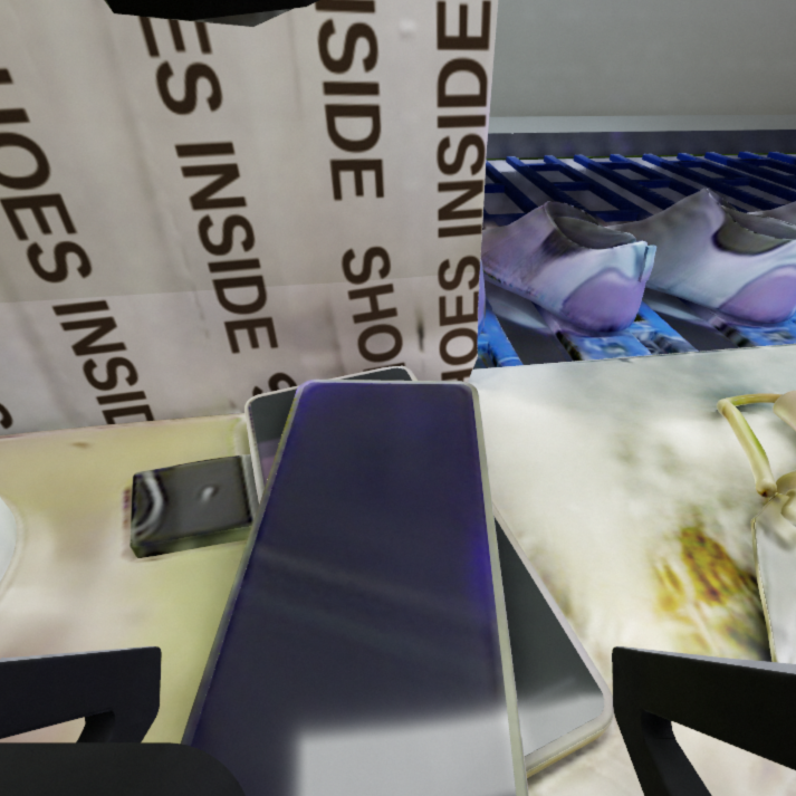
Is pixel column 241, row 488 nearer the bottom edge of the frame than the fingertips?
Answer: No
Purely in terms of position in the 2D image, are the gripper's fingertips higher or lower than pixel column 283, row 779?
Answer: Higher
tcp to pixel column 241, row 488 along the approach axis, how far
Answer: About 8.0 centimeters
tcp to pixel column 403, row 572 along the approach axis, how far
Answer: About 3.8 centimeters
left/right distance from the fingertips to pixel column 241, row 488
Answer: Left by 6.6 centimeters
